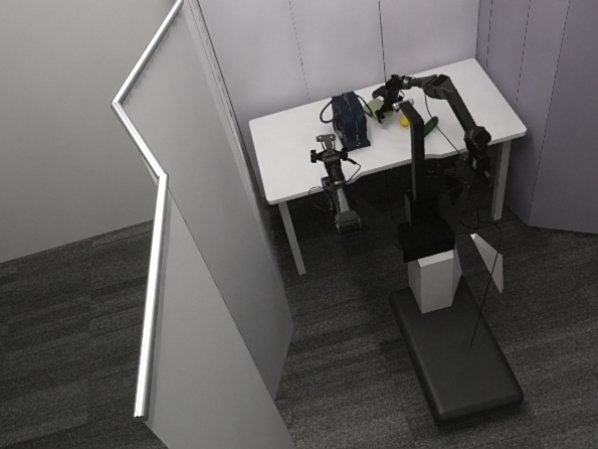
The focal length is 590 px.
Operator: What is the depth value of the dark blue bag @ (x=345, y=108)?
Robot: About 2.70 m from the camera.
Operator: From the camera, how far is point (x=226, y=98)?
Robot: About 2.88 m from the camera.
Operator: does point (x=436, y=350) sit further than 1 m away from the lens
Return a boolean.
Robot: true
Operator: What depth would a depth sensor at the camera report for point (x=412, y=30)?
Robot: That's 2.88 m.
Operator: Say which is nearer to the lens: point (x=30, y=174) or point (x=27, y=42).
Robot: point (x=27, y=42)
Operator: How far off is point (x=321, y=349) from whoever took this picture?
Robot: The camera is 2.93 m from point (x=321, y=349).
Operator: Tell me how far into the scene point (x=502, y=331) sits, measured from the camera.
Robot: Maybe 2.84 m.
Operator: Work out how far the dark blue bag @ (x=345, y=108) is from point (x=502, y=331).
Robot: 1.29 m
